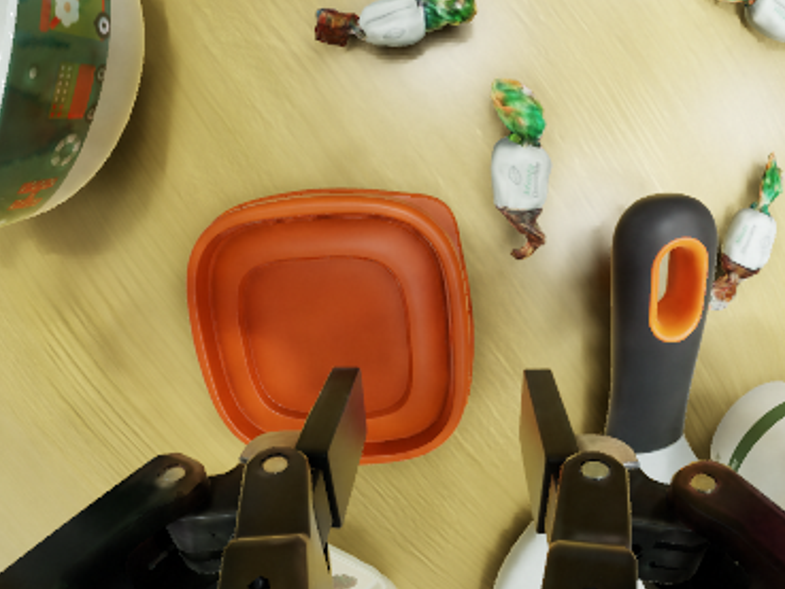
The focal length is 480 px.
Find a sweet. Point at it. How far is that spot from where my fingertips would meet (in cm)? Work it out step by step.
Where the fingertips would meet: pixel (442, 397), depth ≈ 12.4 cm
Sweet: pixel (513, 98), depth ≈ 15.3 cm
Ahead = object depth - fingertip depth = 15.3 - 12.4 = 2.9 cm
Right of the fingertips ≈ 2.3 cm
Down from the fingertips ≈ -9.2 cm
Straight-line distance = sqrt(ahead^2 + right^2 + down^2) = sqrt(2.9^2 + 2.3^2 + (-9.2)^2) = 9.9 cm
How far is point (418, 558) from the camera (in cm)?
22.6
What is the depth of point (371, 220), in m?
0.17
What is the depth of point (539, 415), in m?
0.10
